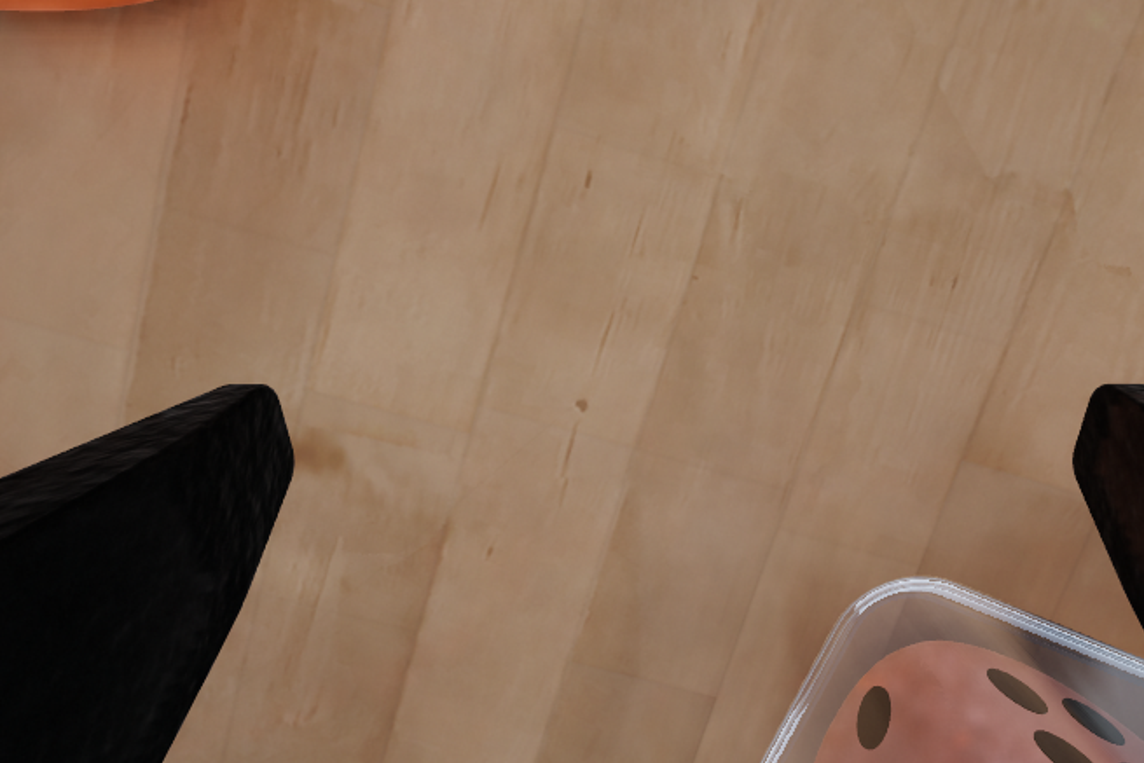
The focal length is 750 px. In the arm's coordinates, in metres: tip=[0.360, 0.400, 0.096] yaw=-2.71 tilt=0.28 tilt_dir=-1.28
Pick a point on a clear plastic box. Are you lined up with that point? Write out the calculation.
Clear plastic box: at (879, 742)
Where the gripper would land: (649, 277)
Gap right in the image ≈ 0.049 m
Gap up in the image ≈ -0.096 m
Image right, in the arm's axes = (cos(yaw), sin(yaw)) = (cos(-2.71), sin(-2.71)) = (-0.908, -0.418)
Image up, in the arm's axes = (-sin(yaw), cos(yaw)) = (0.418, -0.908)
Move = gap right × image right + gap up × image up = 0.049 × (-0.908, -0.418) + (-0.096) × (0.418, -0.908) = (-0.085, 0.067) m
Target = tip + move = (0.360, 0.400) + (-0.085, 0.067) = (0.275, 0.467) m
Distance to move = √((-0.085)² + 0.067²) = 0.108 m
Lined up (within 0.02 m)? 0.108 ≥ 0.02, so no
